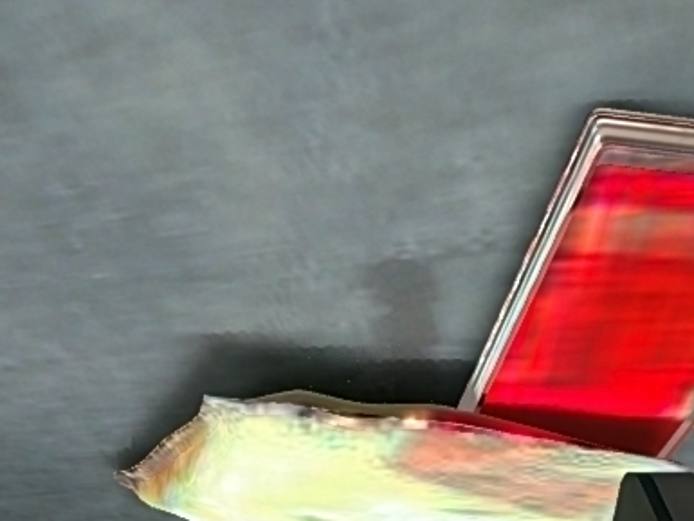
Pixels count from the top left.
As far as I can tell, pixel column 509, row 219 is 29 cm from the camera.
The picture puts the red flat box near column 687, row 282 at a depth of 29 cm.
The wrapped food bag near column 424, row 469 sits 34 cm from the camera.
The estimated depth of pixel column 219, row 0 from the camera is 23 cm.
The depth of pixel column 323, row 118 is 26 cm.
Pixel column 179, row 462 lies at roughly 36 cm from the camera.
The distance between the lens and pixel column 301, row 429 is 32 cm.
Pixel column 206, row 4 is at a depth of 23 cm.
